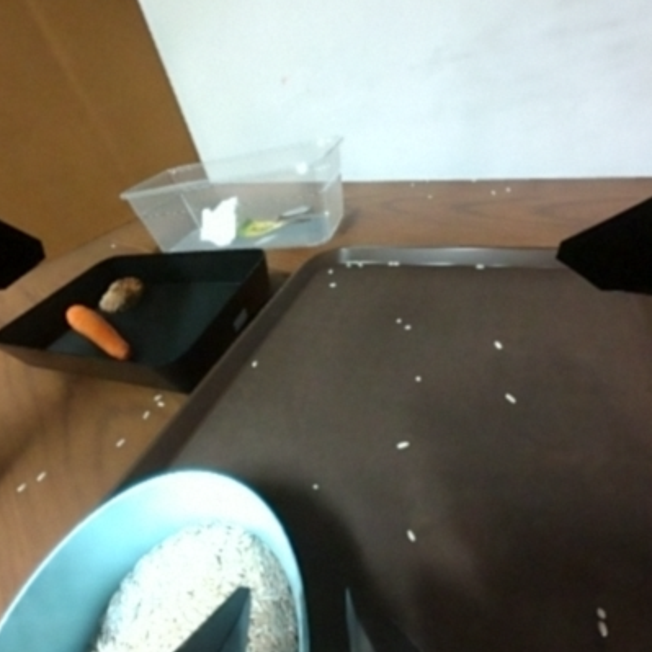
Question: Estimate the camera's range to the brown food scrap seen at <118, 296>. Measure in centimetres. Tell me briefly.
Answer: 34.4 cm, roughly.

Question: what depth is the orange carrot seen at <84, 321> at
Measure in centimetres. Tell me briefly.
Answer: 29.8 cm, roughly.

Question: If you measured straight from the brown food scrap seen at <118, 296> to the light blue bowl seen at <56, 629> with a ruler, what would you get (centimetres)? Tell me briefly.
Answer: I'd say 33.1 cm.

